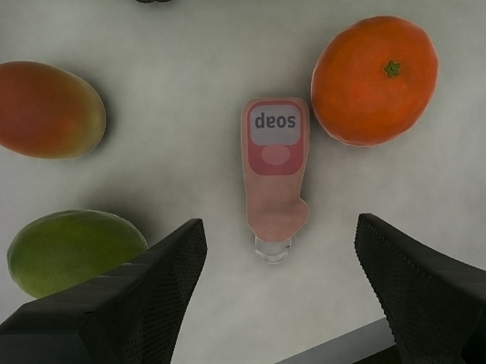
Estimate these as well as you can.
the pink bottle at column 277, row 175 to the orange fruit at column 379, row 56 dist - 0.087 metres
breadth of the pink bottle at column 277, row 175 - 0.043 metres
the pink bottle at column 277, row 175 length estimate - 0.097 metres
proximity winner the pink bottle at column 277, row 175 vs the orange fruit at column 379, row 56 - The orange fruit
